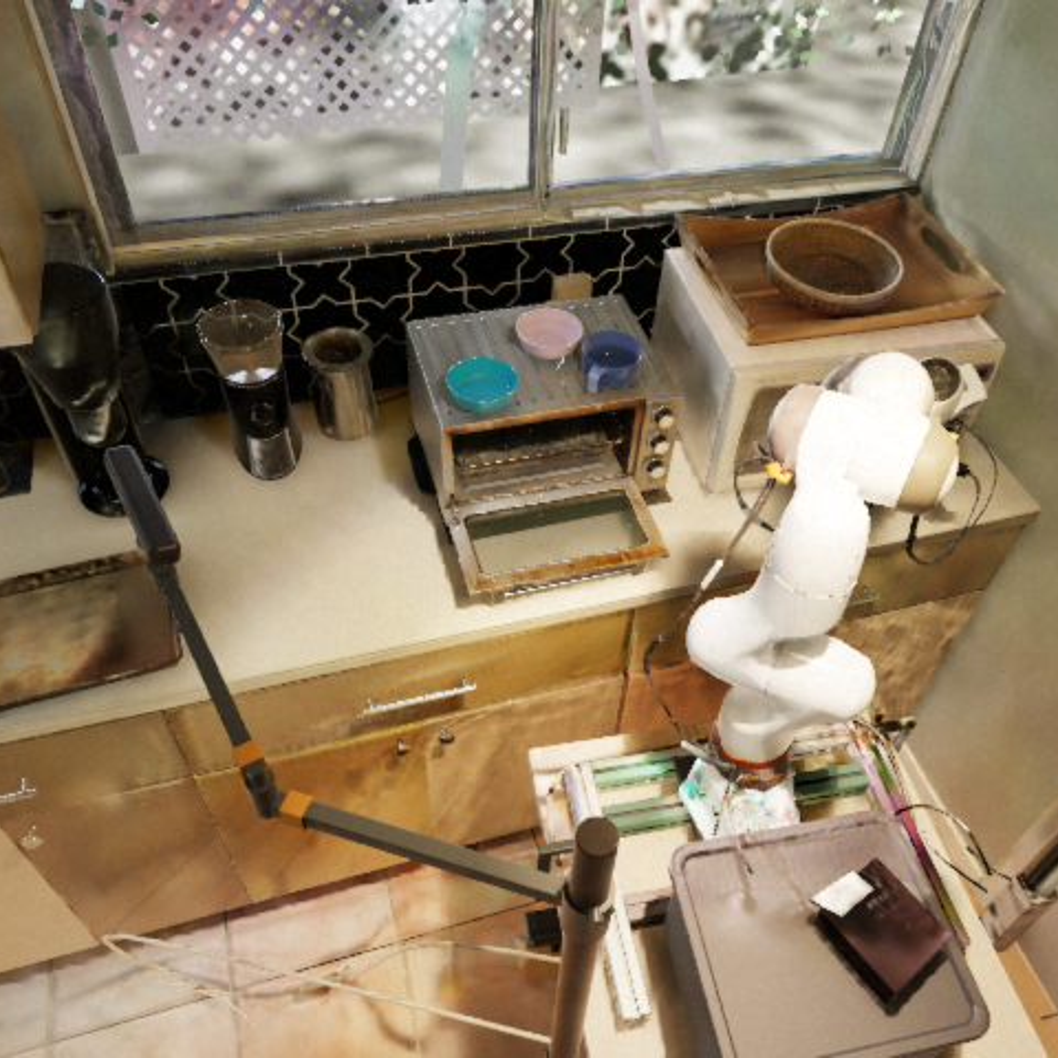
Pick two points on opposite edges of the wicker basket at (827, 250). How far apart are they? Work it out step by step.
True size ≈ 25.2 cm
Opposite edges: (767, 250), (899, 283)
Apparent size = √((899 − 767)² + (283 − 250)²) = 136 px
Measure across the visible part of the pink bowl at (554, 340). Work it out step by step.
True size ≈ 11.1 cm
Opposite edges: (518, 333), (581, 333)
Apparent size = 581 − 518 = 63 px
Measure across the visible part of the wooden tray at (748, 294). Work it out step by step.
True size ≈ 50.6 cm
Opposite edges: (703, 280), (972, 256)
Apparent size = √((972 − 703)² + (280 − 256)²) = 270 px
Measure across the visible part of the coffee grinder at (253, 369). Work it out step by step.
True size ≈ 32.6 cm
Opposite edges: (231, 299), (286, 476)
Apparent size = √((286 − 231)² + (476 − 299)²) = 185 px
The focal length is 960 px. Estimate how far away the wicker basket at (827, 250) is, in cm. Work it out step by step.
Distance from the camera = focal length × true size ÷ apparent size = 960 × 25.2 ÷ 136 = 177.9 cm
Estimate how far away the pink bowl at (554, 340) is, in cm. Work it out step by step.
Distance from the camera = focal length × true size ÷ apparent size = 960 × 11.1 ÷ 63 = 169.1 cm
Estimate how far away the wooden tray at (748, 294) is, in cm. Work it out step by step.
Distance from the camera = focal length × true size ÷ apparent size = 960 × 50.6 ÷ 270 = 179.9 cm
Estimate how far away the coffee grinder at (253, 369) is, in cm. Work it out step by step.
Distance from the camera = focal length × true size ÷ apparent size = 960 × 32.6 ÷ 185 = 169.2 cm
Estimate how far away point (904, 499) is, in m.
1.076
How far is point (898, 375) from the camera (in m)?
1.132
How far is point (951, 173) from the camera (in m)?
1.943
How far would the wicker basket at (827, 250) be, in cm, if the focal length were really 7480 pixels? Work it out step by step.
Distance from the camera = focal length × true size ÷ apparent size = 7480 × 25.2 ÷ 136 = 1386.0 cm
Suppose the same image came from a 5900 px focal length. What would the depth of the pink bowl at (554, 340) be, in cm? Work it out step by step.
Distance from the camera = focal length × true size ÷ apparent size = 5900 × 11.1 ÷ 63 = 1039.5 cm
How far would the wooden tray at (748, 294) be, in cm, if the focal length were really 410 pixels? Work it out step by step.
Distance from the camera = focal length × true size ÷ apparent size = 410 × 50.6 ÷ 270 = 76.8 cm
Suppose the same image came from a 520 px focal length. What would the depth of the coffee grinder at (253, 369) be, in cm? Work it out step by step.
Distance from the camera = focal length × true size ÷ apparent size = 520 × 32.6 ÷ 185 = 91.6 cm
